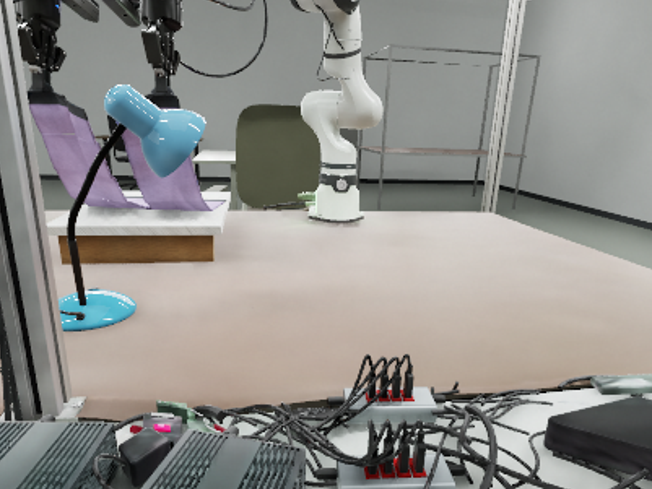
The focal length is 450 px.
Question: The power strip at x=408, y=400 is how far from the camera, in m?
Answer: 0.497 m

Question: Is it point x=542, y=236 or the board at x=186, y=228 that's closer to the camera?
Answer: the board at x=186, y=228

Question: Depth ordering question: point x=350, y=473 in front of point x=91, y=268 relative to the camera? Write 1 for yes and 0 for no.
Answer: 1

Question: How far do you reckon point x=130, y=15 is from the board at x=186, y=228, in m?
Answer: 0.425 m

